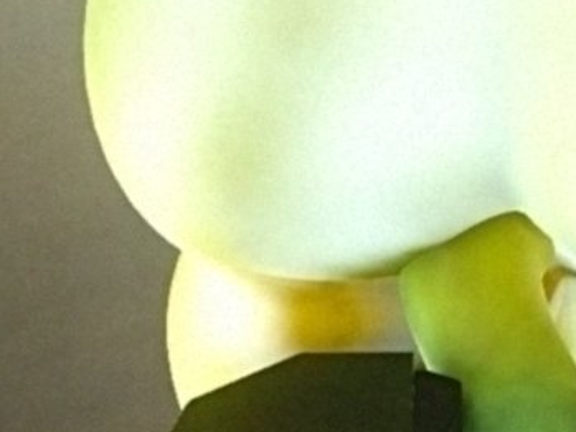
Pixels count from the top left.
Pixel x=4, y=236 to pixel x=81, y=17, how far in cm? A rough figure will do. Answer: Roughly 3cm in a straight line.
Order pixel x=4, y=236 and pixel x=253, y=15 by distance to the camera: which is closest? Answer: Pixel x=253, y=15, I think.
At what distance from the camera does pixel x=63, y=269 appear in cm? A rough figure will do. Answer: It's 20cm away.
Which is closest to the camera between pixel x=132, y=68 and pixel x=81, y=17? Answer: Pixel x=132, y=68 is closer to the camera.
Please compare pixel x=297, y=200 and pixel x=18, y=137 and say which is nearer to the camera. Answer: Pretty sure it's pixel x=297, y=200.
